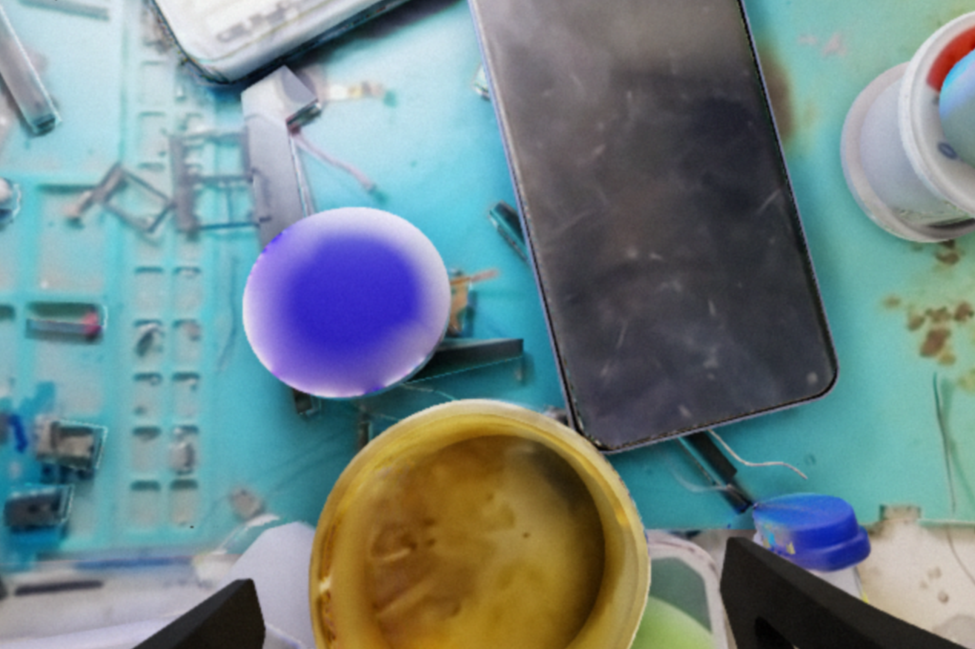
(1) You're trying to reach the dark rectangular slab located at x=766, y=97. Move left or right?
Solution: Right.
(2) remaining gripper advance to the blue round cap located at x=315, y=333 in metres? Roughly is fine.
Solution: About 0.05 meters.
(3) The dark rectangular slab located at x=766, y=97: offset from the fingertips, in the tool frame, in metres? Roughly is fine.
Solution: 0.08 meters to the right, 0.09 meters up, 0.09 meters forward.
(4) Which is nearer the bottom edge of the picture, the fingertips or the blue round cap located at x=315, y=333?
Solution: The fingertips.
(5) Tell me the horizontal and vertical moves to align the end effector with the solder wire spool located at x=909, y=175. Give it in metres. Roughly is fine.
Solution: 0.11 meters to the right, 0.07 meters up.
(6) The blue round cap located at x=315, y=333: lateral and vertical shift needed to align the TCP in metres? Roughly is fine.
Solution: 0.04 meters to the left, 0.04 meters up.
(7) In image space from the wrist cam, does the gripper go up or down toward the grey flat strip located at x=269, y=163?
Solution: Up.
